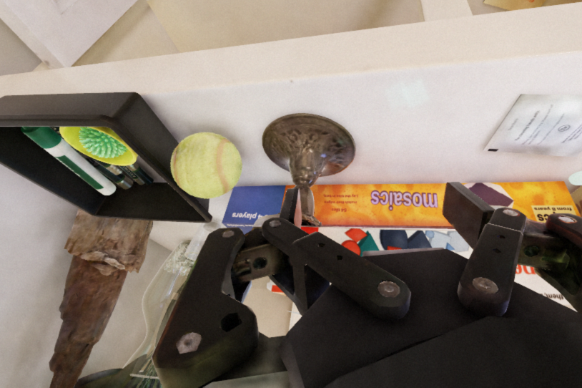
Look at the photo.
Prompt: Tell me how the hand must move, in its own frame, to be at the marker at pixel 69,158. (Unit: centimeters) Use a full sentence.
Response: Measured from the fingertips in the gripper's own frame, the marker at pixel 69,158 lies 29.7 centimeters left, 1.7 centimeters down and 12.7 centimeters forward.

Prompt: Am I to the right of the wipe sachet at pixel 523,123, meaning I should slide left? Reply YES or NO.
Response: NO

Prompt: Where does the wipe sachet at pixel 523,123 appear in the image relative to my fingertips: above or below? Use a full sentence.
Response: The wipe sachet at pixel 523,123 appears above the fingertips in the image.

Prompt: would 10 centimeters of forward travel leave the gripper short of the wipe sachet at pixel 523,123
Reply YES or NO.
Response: NO

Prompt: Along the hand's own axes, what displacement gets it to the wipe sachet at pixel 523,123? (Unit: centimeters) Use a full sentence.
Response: Using the gripper's own axes, the move from the fingertips to the wipe sachet at pixel 523,123 is 13.5 centimeters right, 3.0 centimeters up and 6.2 centimeters forward.

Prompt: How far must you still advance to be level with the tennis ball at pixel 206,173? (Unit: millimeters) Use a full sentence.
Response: Counting only the direction the gripper points, the tennis ball at pixel 206,173 is ahead of the jaw tips by 69 millimeters.

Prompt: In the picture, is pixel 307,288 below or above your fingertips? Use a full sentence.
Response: Pixel 307,288 appears below the fingertips in the picture.

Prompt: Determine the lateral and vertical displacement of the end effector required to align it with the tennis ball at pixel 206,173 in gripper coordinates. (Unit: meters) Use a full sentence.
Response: To line the gripper up with the tennis ball at pixel 206,173 in its own frame, it should move 0.129 meters left and 0.013 meters down.

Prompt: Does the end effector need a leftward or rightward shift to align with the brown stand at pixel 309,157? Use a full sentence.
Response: To reach the brown stand at pixel 309,157, the hand has to go left.

